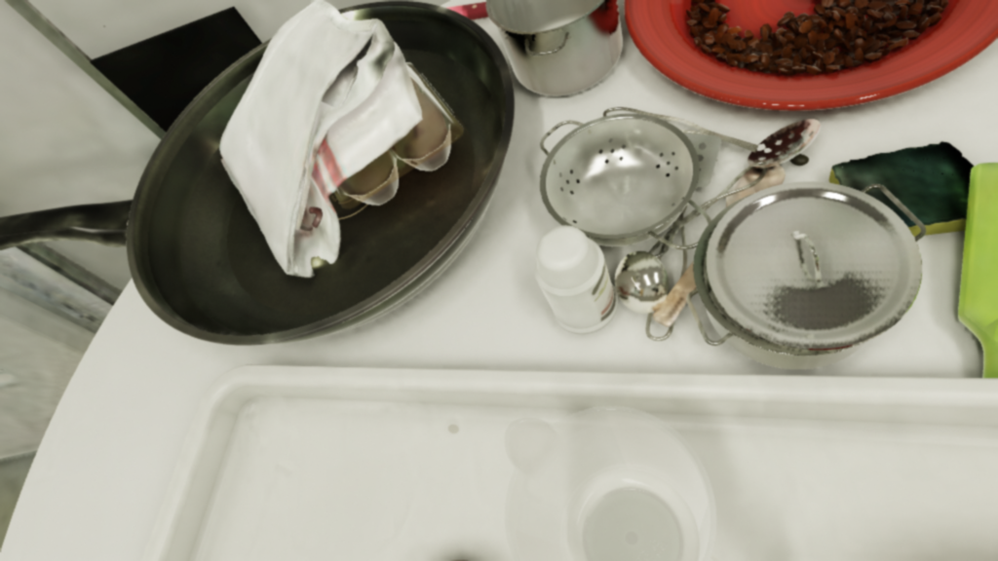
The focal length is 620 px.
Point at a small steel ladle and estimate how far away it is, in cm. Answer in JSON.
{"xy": [631, 283], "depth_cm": 36.1}
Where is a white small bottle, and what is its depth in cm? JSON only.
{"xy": [577, 305], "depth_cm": 34.9}
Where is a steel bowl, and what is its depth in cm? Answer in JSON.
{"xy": [634, 203], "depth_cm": 40.6}
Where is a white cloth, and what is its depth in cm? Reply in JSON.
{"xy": [307, 147], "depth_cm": 41.2}
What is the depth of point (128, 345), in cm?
49.3
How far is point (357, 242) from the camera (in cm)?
46.7
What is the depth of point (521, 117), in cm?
48.7
